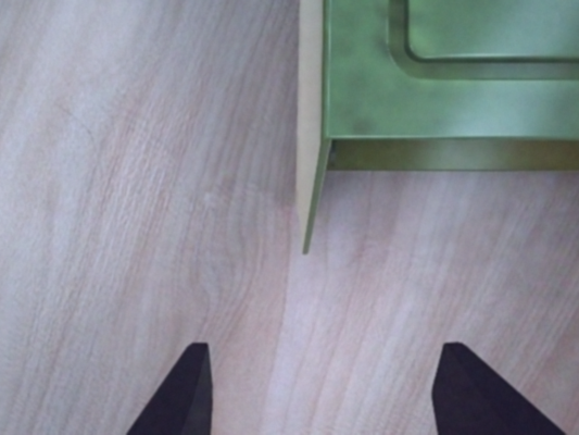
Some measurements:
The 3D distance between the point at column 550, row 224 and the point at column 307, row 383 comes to 12.2 cm.
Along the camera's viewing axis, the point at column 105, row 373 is 22.6 cm out.
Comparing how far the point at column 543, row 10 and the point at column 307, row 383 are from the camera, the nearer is the point at column 543, row 10.
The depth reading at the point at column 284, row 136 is 22.2 cm.
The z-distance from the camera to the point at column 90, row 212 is 22.1 cm.
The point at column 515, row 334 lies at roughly 23.0 cm from the camera.
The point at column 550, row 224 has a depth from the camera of 22.7 cm.
